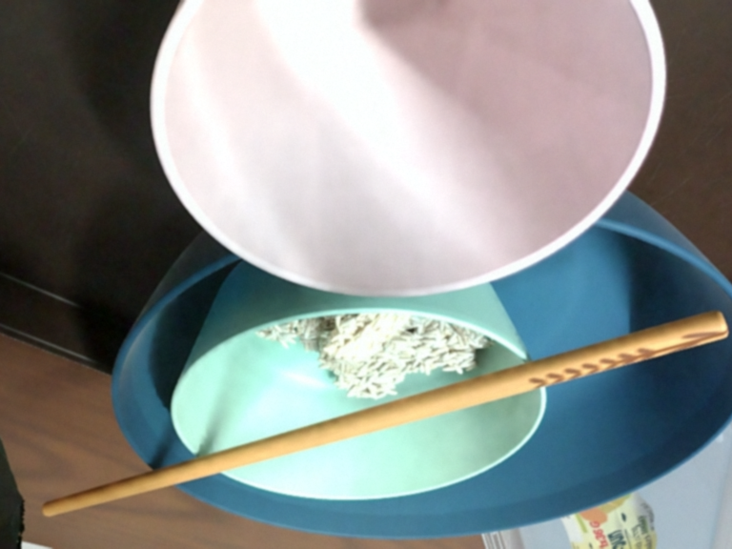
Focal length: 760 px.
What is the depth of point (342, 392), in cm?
30.8
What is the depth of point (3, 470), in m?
0.086
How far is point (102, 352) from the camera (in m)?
0.286
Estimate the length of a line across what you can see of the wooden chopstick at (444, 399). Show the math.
Actual size ~ 23.3 cm
Edge pixels: (43, 511), (725, 322)
Size in the image = sqrt((725 - 43)**2 + (511 - 322)**2) = 708 px
